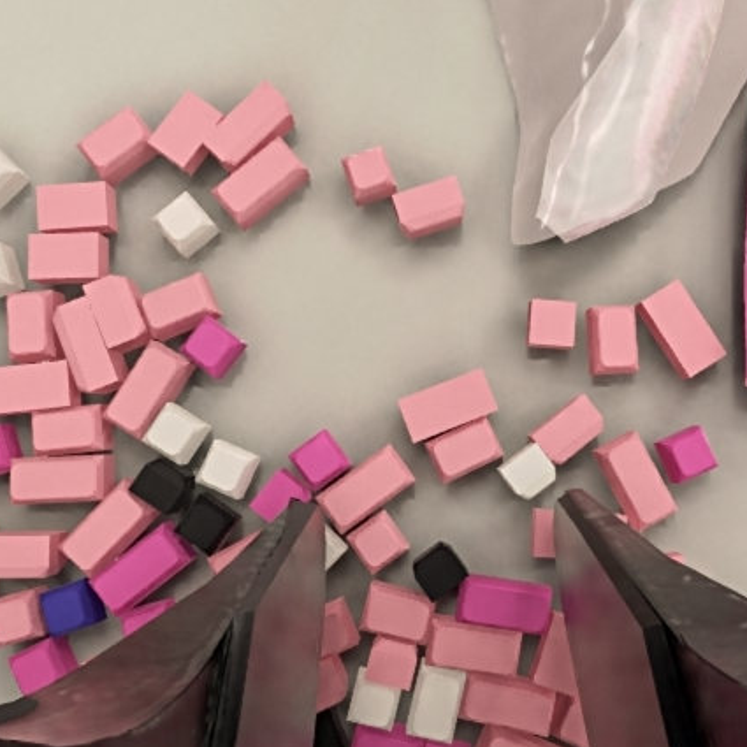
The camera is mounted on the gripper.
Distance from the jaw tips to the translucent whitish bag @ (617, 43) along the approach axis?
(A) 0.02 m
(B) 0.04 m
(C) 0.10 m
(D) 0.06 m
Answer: D
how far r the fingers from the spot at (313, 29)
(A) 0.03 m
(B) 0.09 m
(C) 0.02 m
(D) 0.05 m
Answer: B
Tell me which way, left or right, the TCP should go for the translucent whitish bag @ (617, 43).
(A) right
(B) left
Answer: A
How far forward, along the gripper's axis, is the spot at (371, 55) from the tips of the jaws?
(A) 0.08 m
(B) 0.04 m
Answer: A
